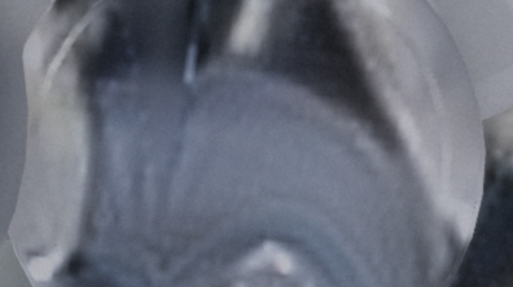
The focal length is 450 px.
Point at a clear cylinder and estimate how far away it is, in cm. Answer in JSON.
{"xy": [303, 129], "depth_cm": 7.2}
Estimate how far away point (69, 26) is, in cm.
7.2
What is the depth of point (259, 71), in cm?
7.2
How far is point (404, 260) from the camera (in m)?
0.073
